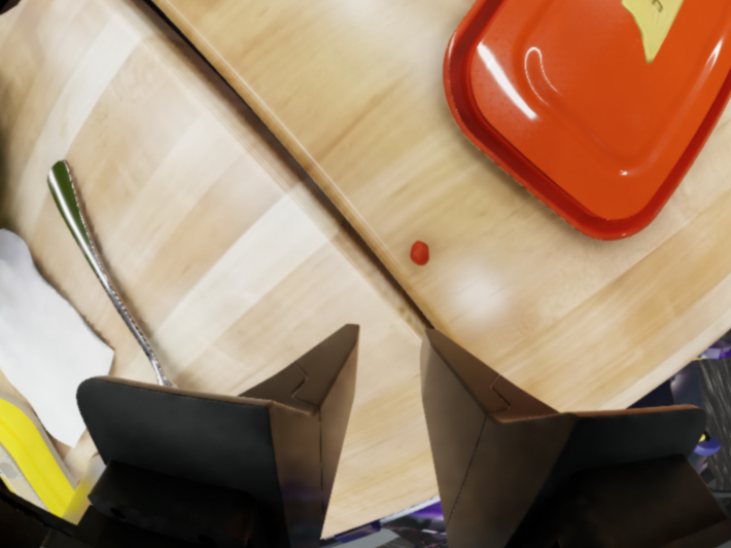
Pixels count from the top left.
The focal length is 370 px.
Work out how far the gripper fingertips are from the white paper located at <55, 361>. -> 242 mm
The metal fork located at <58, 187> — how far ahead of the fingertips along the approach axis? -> 50 mm
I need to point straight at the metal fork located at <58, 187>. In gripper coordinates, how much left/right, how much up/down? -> 171 mm left; 58 mm up
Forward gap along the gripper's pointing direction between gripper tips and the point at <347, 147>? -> 52 mm
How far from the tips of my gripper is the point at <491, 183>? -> 80 mm
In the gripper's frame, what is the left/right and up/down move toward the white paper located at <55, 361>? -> 229 mm left; 55 mm down
